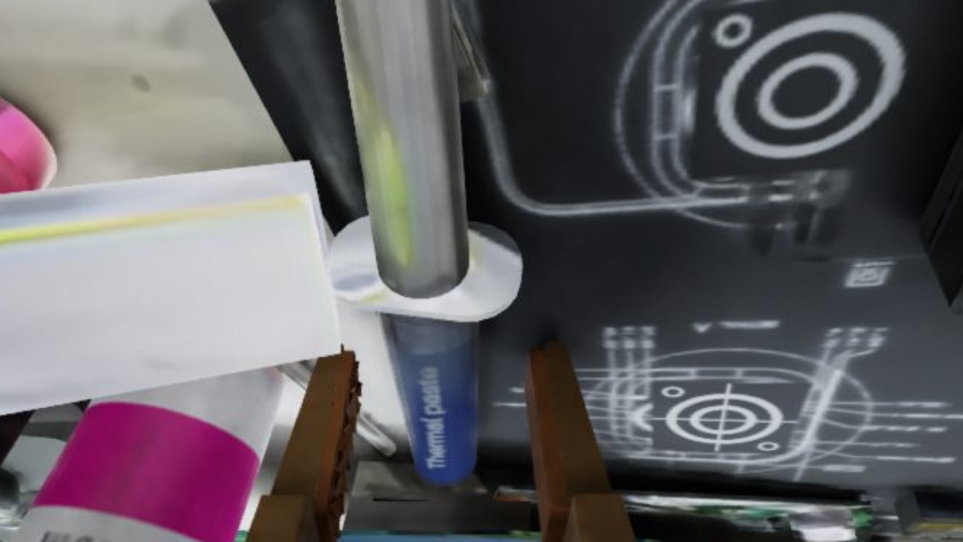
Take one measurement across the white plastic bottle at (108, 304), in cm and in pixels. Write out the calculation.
Real span ≈ 2.7 cm
Endpoints: (95, 183), (118, 393)
Span in pixels = √((118 − 95)² + (393 − 183)²) = 211 px
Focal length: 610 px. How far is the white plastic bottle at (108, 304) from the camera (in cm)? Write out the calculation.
Distance from the camera = focal length × real span / span in pixels = 610 × 2.7 / 211 = 7.8 cm
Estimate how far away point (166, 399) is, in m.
0.126
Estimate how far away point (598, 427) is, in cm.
15.1
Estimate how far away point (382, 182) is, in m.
0.072
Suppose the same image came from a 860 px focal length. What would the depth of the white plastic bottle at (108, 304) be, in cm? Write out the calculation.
Distance from the camera = focal length × real span / span in pixels = 860 × 2.7 / 211 = 11.0 cm
